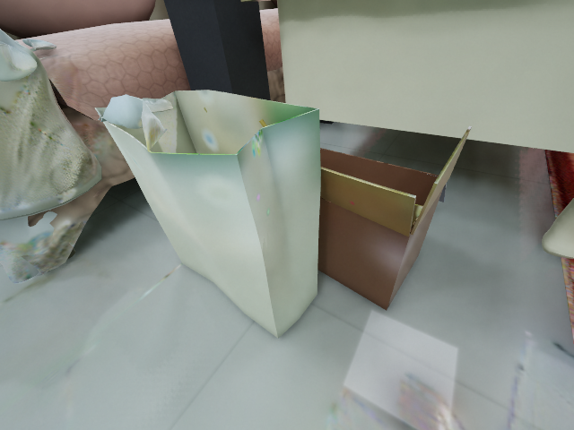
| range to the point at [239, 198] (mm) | 224 |
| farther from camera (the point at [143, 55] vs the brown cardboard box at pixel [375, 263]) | point at [143, 55] |
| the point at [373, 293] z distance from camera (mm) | 417 |
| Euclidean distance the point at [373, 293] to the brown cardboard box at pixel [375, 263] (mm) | 73 |
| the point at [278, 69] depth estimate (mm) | 881 |
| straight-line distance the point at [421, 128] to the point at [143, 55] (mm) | 599 |
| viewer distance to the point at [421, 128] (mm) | 464 |
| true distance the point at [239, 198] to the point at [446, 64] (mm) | 402 |
